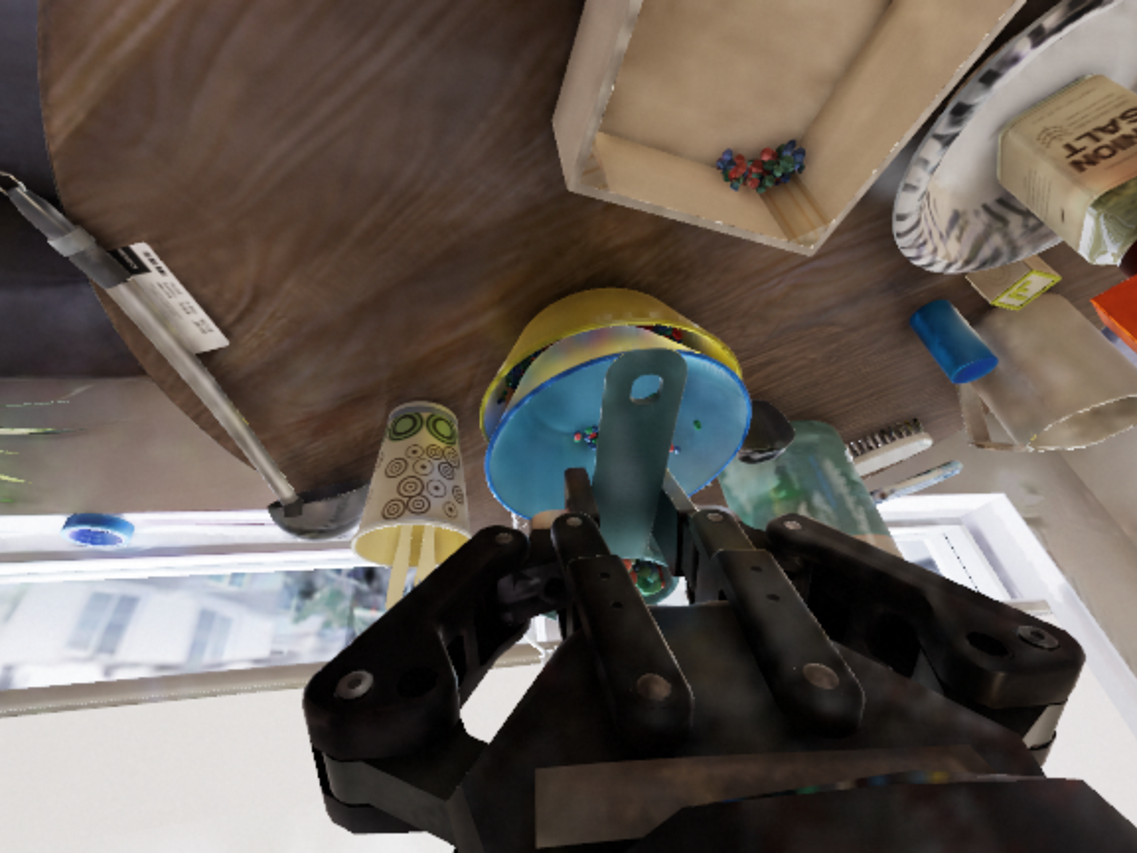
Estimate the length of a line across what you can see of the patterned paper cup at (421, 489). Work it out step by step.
Physical size ≈ 7.3 cm
Edge pixels: (373, 474), (467, 504)
Apparent size = √((467 - 373)² + (504 - 474)²) = 99 px
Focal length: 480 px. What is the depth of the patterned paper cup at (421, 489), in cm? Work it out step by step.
Distance = focal length · physical size / apparent size = 480 · 7.3 / 99 = 35.4 cm
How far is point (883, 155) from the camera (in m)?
0.204
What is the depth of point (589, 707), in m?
0.075
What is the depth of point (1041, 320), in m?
0.353
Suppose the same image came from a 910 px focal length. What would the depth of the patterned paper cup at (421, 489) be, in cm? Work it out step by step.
Distance = focal length · physical size / apparent size = 910 · 7.3 / 99 = 67.1 cm
